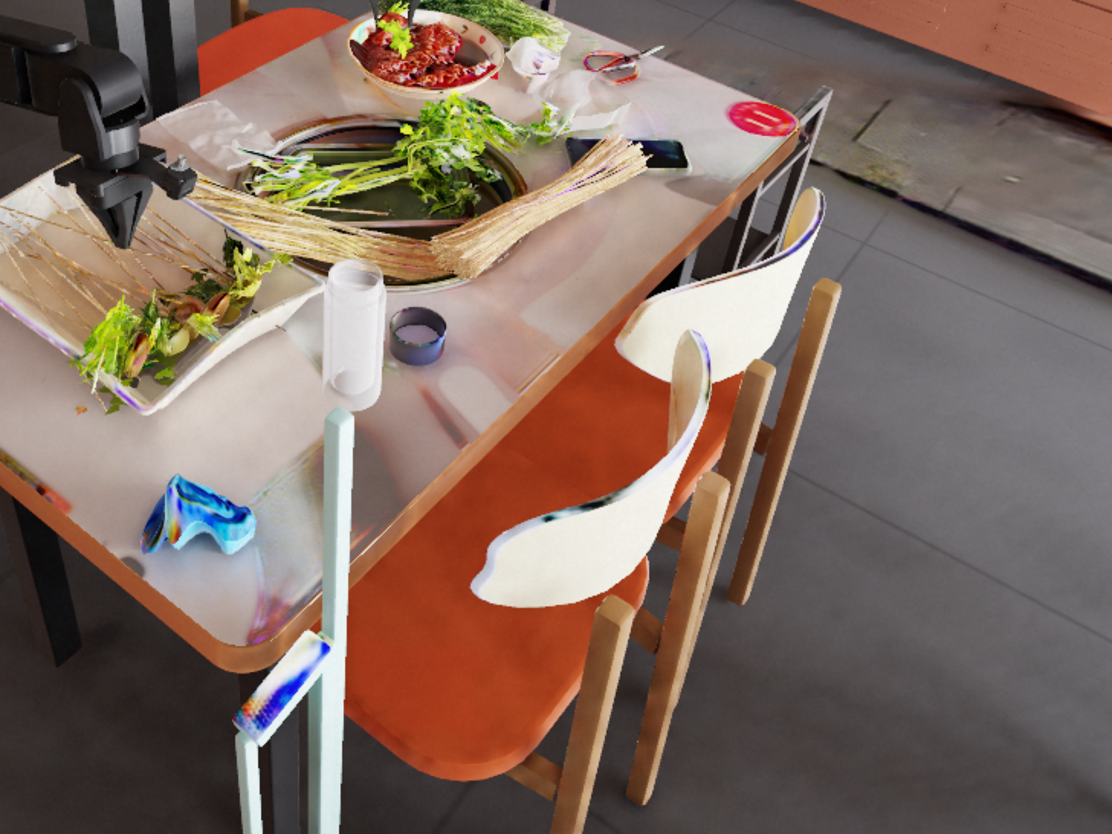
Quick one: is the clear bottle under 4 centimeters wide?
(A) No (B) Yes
(A)
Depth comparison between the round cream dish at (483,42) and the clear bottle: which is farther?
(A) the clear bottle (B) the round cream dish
(B)
